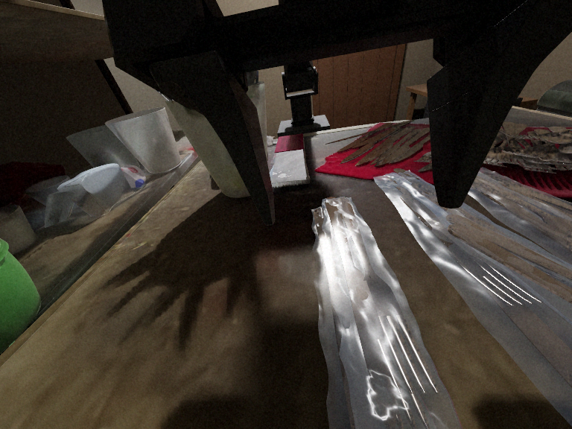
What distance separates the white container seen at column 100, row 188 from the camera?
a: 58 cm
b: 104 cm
a: 58 cm
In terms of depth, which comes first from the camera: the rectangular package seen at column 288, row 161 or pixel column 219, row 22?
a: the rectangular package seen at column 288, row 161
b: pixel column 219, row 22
b: pixel column 219, row 22
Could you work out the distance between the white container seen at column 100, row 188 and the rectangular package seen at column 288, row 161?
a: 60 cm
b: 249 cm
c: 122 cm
a: 60 cm
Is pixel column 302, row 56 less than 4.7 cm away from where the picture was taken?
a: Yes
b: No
b: No
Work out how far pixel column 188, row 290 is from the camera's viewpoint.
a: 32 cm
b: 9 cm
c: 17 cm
c: 17 cm
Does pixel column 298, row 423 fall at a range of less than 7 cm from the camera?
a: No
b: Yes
a: No
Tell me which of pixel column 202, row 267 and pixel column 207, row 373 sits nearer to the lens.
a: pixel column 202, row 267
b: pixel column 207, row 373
b: pixel column 207, row 373
